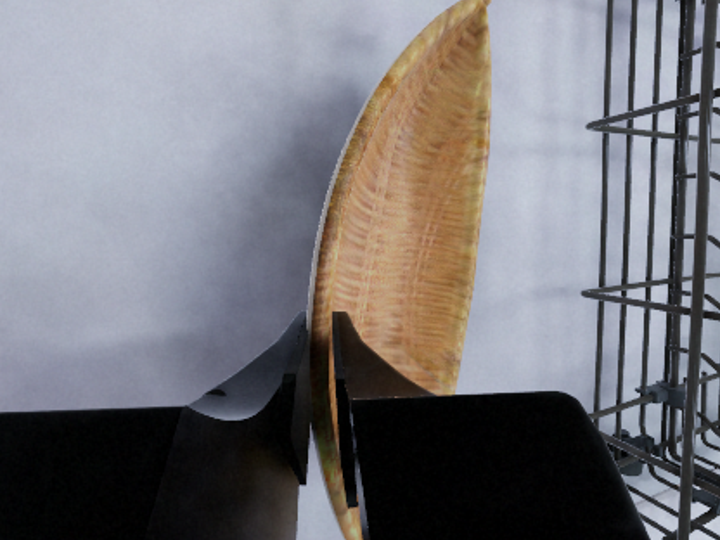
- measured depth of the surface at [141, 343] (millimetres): 170
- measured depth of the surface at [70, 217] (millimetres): 151
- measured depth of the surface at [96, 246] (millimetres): 157
